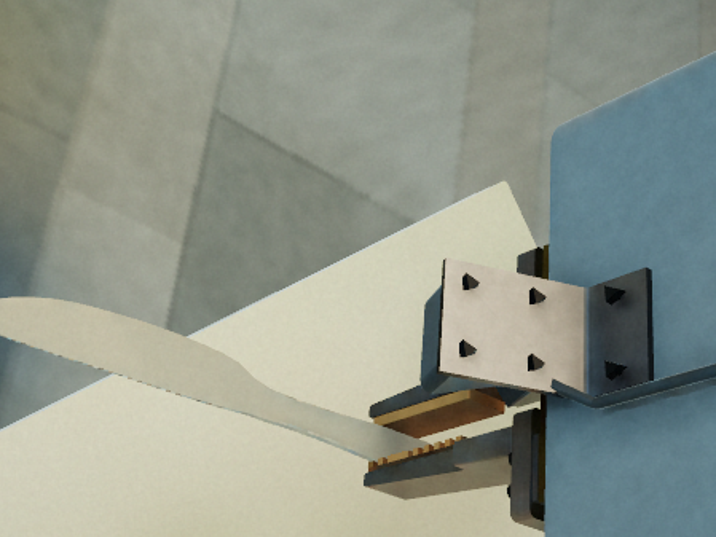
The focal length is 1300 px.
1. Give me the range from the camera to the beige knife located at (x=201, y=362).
The depth is 329 mm.
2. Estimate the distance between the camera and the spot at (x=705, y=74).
293 mm, roughly.
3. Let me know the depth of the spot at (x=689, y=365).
Roughly 267 mm.
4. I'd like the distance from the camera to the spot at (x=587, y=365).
Roughly 286 mm from the viewpoint.
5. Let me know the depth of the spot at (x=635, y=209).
Approximately 295 mm.
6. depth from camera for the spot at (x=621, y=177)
Looks like 302 mm.
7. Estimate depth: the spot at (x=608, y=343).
Looks like 284 mm.
